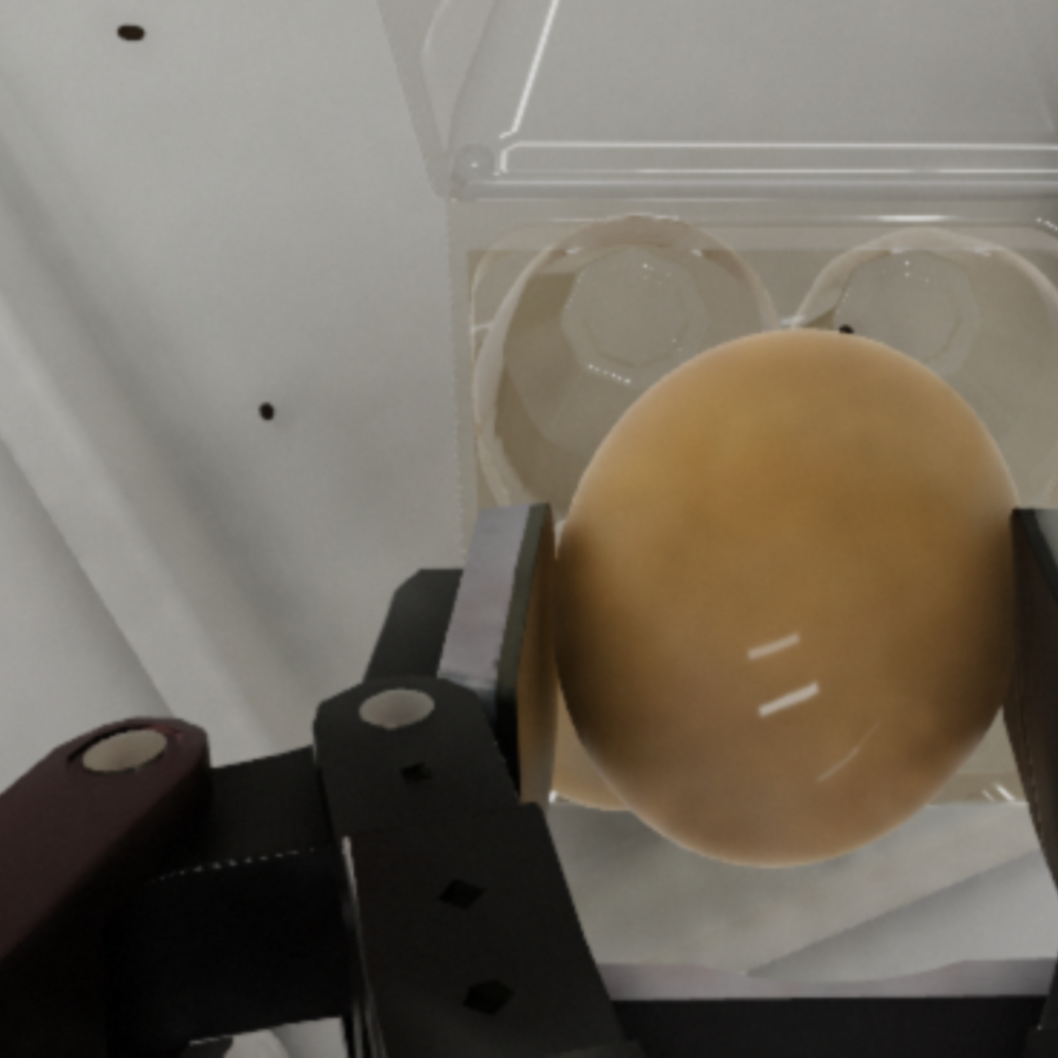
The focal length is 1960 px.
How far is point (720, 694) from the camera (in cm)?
15.9
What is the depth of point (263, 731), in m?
0.343
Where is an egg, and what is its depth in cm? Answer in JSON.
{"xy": [737, 501], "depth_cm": 16.6}
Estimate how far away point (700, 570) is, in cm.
16.3
